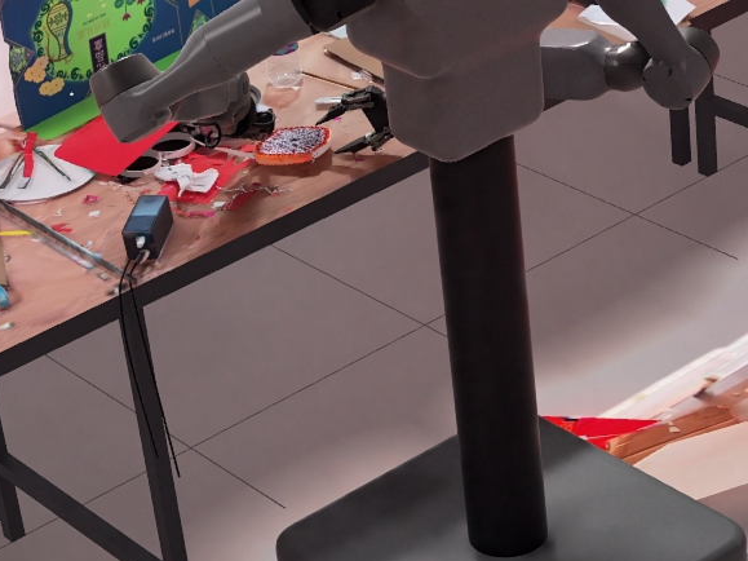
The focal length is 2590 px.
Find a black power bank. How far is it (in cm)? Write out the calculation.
Location: (149, 215)
Edges: (127, 219), (166, 236)
Size in pixels = √((166 - 127)² + (236 - 219)²) = 43 px
Physical size ≈ 7.1 cm
Distance = focal length × physical size / size in pixels = 2590 × 7.1 / 43 = 427.7 cm
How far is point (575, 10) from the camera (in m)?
4.656
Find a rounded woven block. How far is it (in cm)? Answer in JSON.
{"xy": [290, 150], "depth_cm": 427.3}
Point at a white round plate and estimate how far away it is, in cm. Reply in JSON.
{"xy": [43, 173], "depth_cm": 437.4}
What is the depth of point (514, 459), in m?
4.067
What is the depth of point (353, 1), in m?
3.547
